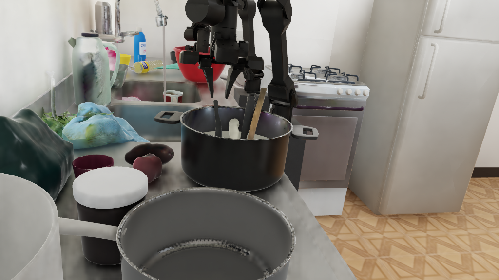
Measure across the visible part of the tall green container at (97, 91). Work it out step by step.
Actual size: about 13.9 cm
Edges: (72, 71), (117, 71)
Apparent size = 117 - 72 = 45 px
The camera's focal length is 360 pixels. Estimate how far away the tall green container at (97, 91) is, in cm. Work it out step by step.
Depth = focal length * actual size / apparent size = 360 * 13.9 / 45 = 111.2 cm
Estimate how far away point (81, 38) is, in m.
1.122
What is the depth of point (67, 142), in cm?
71.5
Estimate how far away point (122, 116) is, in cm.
129.3
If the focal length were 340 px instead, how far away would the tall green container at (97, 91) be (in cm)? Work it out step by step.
Depth = focal length * actual size / apparent size = 340 * 13.9 / 45 = 105.0 cm
